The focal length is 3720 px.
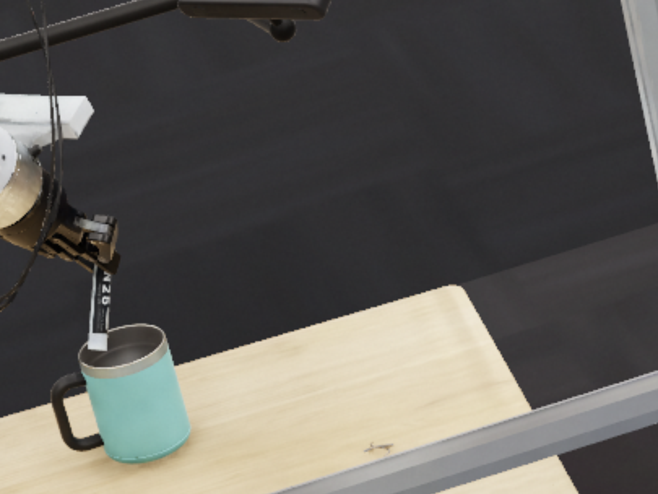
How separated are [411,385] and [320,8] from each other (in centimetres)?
38.6

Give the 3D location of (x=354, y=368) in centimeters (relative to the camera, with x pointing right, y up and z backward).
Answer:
(2.6, -12.3, -377.3)

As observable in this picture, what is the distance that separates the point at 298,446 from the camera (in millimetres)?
3650

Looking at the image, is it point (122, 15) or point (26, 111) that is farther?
point (122, 15)

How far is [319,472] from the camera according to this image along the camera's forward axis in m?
3.592

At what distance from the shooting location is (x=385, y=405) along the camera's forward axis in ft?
12.089

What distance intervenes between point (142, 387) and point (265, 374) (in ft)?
0.644

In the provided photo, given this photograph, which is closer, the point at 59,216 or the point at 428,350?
the point at 59,216

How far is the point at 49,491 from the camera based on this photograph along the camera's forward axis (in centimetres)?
368.3

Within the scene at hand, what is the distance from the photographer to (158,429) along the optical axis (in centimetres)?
367.1

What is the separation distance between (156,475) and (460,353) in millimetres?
336

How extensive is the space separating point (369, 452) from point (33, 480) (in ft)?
1.158

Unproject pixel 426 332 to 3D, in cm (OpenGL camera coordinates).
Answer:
(10.0, -8.7, -380.9)

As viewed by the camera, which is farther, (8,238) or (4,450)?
(4,450)

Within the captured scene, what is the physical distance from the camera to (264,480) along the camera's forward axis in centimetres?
360.3

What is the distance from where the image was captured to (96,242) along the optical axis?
355.4 cm

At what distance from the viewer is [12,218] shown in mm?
3480

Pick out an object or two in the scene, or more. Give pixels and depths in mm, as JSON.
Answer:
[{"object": "teal cup", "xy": [137, 402], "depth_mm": 3654}, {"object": "marker", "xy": [104, 290], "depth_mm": 3644}]
